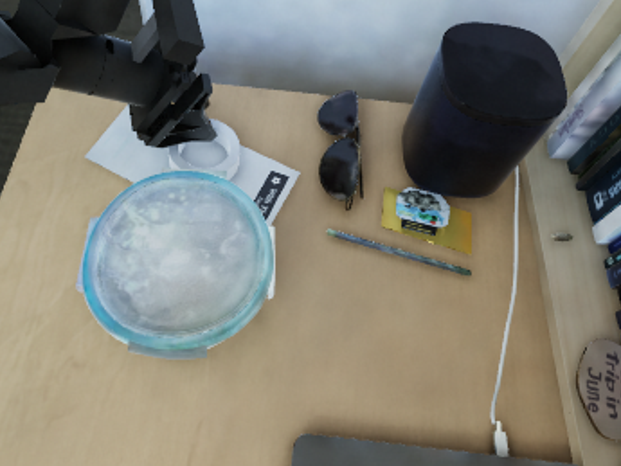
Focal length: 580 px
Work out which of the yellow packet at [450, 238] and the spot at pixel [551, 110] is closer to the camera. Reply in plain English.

That would be the spot at pixel [551, 110].

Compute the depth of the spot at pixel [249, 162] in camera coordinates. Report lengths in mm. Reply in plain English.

That's 645 mm.

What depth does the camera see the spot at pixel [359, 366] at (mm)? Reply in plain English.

Roughly 577 mm from the viewpoint.

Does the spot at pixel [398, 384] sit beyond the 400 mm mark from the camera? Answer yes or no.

Yes

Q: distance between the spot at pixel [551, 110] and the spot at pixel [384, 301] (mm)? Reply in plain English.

It comes to 245 mm.

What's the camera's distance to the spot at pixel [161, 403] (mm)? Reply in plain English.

Close to 544 mm.

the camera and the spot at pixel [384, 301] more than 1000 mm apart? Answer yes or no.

No

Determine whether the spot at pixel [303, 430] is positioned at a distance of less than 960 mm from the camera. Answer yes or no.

Yes

